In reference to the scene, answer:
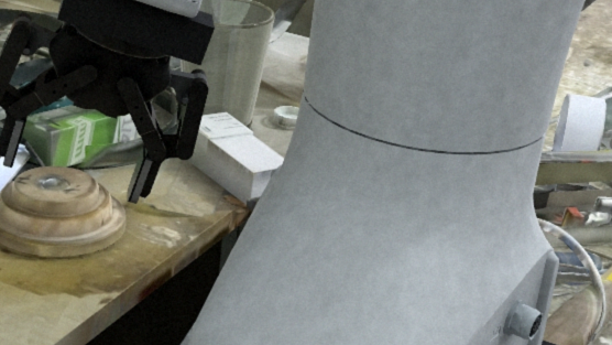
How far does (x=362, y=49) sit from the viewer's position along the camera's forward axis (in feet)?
1.49

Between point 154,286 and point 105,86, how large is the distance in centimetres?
13.8

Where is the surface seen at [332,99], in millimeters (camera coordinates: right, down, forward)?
(11, -30, 473)

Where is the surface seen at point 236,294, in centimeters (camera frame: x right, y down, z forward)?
(-3.0, 5.2, 46.6)

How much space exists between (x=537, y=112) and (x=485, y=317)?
88mm

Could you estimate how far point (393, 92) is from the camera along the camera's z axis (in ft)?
1.49

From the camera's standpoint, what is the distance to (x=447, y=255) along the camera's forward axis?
46.4 cm

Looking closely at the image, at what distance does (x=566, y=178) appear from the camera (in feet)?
3.43

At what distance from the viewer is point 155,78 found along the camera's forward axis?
2.456 ft

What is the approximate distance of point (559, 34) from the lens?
0.46 meters

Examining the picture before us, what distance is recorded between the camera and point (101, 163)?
851 mm

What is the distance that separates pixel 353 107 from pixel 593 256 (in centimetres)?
53.1

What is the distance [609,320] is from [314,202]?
0.46 meters

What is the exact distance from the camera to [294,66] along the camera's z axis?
111.7cm
